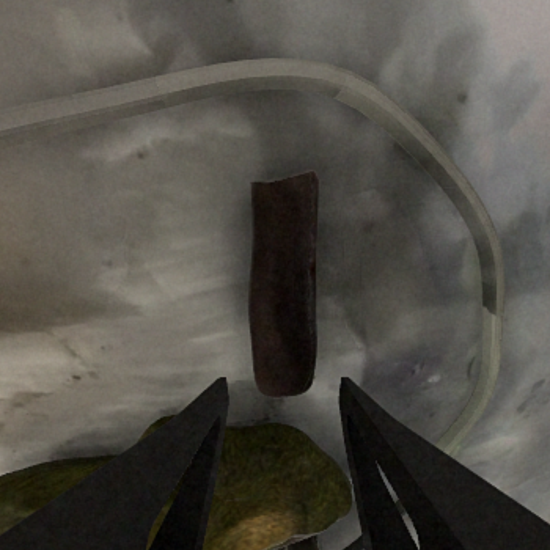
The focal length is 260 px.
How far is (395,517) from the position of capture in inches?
2.73

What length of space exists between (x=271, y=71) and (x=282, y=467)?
0.172m

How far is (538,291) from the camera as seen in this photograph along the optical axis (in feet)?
0.477

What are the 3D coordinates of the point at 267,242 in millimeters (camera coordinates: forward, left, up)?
(96, 2, 10)

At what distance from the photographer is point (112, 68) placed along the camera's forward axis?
94 mm

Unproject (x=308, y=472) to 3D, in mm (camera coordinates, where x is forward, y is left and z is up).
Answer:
(136, -20, -116)

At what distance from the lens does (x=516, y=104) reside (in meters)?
0.111

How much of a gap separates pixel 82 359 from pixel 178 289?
0.062 metres

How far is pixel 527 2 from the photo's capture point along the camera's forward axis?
0.100m

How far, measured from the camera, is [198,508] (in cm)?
7.4

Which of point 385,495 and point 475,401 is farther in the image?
point 475,401

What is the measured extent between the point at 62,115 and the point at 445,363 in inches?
8.38

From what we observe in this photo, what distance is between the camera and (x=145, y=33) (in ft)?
0.304

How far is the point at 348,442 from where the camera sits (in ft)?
0.291

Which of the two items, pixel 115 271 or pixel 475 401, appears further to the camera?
pixel 475 401

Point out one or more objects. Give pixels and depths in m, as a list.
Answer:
- long thin strip (255,76): 0.089 m
- dark brown block (289,307): 0.104 m

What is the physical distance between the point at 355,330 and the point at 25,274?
6.07 inches

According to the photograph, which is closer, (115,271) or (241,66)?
(241,66)
